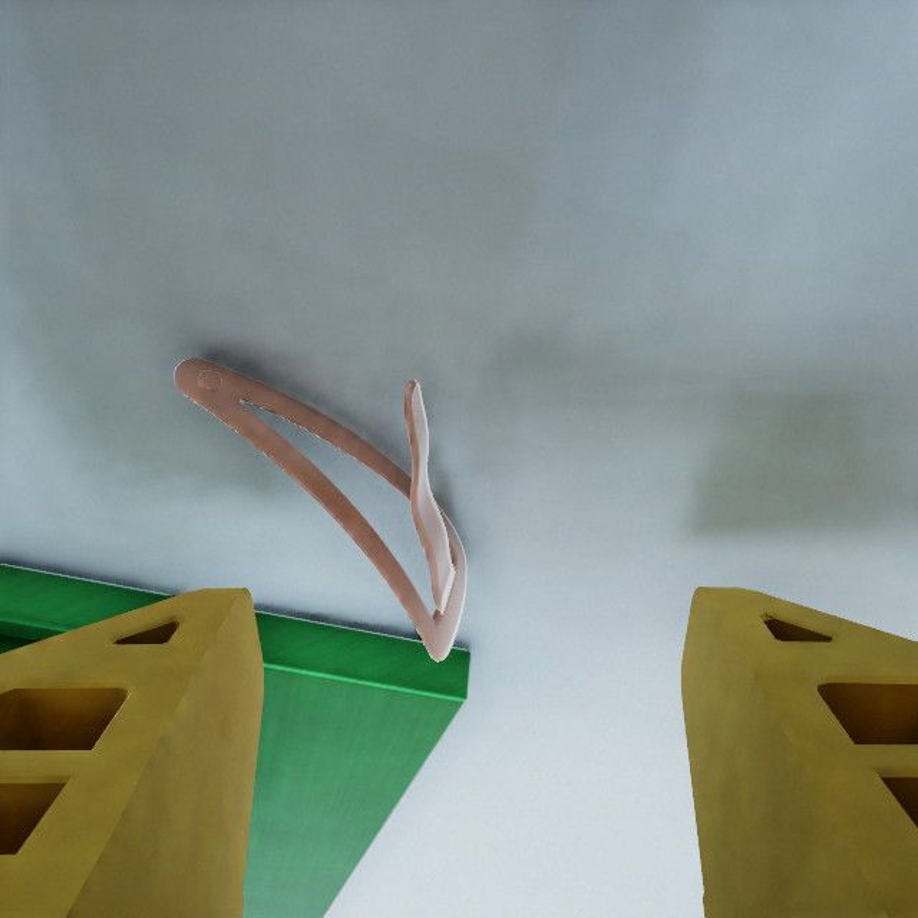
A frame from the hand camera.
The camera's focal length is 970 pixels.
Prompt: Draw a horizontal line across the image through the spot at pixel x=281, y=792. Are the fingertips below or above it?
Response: Above.

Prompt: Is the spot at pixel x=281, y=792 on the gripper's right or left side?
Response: Left.

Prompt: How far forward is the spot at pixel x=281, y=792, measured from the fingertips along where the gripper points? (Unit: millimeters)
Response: 32 millimeters.

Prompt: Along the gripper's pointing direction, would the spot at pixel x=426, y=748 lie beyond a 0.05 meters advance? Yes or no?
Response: No.

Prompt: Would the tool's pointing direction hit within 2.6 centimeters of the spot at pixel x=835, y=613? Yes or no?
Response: No.

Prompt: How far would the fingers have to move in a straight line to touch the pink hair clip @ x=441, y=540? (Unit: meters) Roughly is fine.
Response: 0.01 meters.

